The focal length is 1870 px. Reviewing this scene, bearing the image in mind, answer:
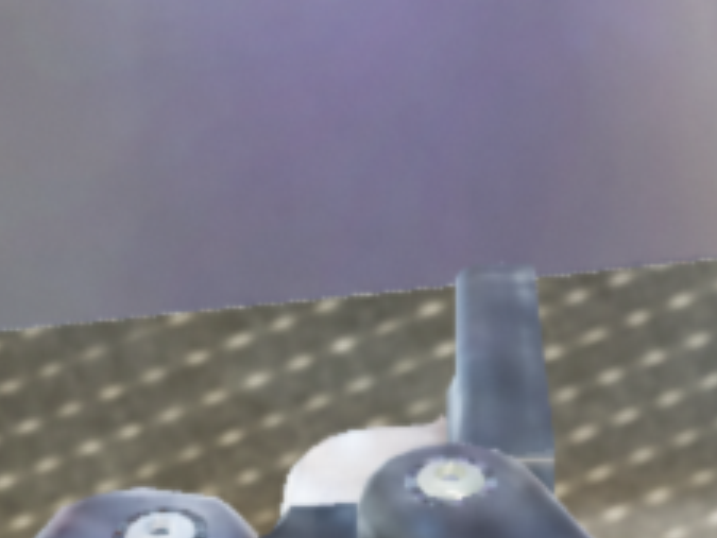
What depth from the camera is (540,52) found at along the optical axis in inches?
12.53

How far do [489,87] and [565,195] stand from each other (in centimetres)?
2.3

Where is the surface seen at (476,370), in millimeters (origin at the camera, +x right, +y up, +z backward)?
(9, -8, -142)

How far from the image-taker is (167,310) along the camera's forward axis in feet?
1.05

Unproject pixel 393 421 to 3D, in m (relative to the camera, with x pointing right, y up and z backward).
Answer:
(0.019, -0.082, -1.013)

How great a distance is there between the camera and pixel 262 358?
101.0cm

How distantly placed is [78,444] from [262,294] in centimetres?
71.3

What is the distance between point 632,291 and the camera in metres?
1.01

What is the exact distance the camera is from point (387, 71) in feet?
1.05

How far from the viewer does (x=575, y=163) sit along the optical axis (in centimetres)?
31.8

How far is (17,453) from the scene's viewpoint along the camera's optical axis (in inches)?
39.96

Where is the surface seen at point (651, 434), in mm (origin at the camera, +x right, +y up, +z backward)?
(159, -89, -1013)

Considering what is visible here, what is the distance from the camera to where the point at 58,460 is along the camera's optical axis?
1015 mm

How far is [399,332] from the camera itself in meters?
1.01
